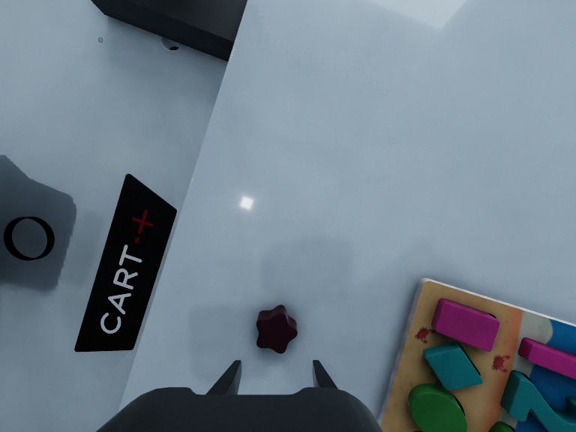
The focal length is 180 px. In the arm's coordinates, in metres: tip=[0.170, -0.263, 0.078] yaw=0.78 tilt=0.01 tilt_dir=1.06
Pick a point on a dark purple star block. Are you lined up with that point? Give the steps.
Dark purple star block: pixel (271, 331)
Going straight down, the gripper lands at: (278, 346)
Error right in the picture ≈ -0.004 m
Error up in the picture ≈ 0.013 m
Picture right, in the arm's axes = (cos(yaw), sin(yaw)) = (cos(0.78), sin(0.78)) = (0.711, 0.703)
Picture up, in the arm's axes = (-sin(yaw), cos(yaw)) = (-0.703, 0.711)
Move = error right · picture right + error up · picture up = -0.004 · (0.711, 0.703) + 0.013 · (-0.703, 0.711) = (-0.012, 0.006) m
Target = tip + move = (0.170, -0.263) + (-0.012, 0.006) = (0.158, -0.257) m
Length of the move = √((-0.012)² + 0.006²) = 0.013 m
Lined up (within 0.02 m)? 0.013 < 0.02, so yes
